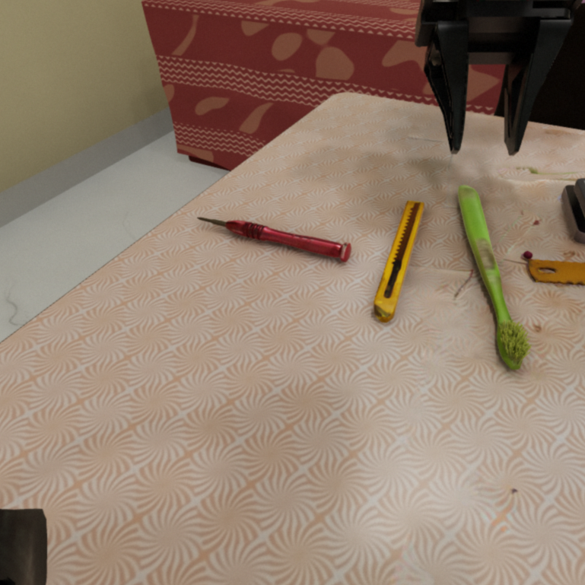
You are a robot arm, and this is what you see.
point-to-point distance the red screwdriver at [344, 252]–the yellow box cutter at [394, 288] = 47 mm
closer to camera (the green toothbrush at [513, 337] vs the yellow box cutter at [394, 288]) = The green toothbrush
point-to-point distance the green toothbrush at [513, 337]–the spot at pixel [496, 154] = 256 mm
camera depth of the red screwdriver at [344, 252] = 331 mm
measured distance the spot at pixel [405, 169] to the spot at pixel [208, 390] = 279 mm
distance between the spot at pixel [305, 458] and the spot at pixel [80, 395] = 124 mm
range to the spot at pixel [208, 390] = 261 mm
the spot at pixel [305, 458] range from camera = 226 mm
